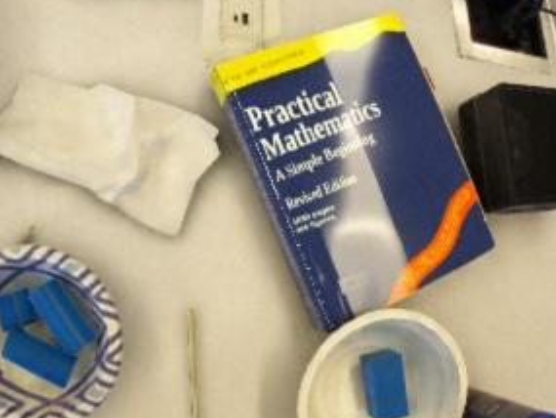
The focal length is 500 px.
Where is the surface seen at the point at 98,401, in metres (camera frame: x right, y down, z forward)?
(-0.141, 0.153, 0.360)

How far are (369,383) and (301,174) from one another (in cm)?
19.3

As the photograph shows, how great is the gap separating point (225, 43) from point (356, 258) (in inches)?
9.11

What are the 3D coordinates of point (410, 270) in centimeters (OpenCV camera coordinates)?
(11.4, 5.3, 41.9)

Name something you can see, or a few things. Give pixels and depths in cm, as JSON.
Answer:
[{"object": "white paper napkin", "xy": [129, 145], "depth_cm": 39.9}, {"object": "blue textbook", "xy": [350, 94], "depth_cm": 42.3}, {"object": "blue block", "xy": [381, 368], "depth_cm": 41.3}]

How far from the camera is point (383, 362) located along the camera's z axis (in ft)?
1.359

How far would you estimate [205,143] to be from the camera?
0.420 metres

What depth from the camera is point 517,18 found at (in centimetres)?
53.9

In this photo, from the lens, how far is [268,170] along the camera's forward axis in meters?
0.405

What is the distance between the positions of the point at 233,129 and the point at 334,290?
164 millimetres

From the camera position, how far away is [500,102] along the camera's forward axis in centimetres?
43.0

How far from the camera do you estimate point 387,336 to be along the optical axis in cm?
44.2

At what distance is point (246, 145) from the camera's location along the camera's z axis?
16.11 inches

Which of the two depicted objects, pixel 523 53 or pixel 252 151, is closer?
pixel 252 151

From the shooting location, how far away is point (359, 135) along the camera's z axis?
0.421m

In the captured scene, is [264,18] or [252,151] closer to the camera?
[252,151]

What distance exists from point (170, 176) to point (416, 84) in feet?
0.772

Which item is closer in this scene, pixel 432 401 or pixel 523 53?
pixel 432 401
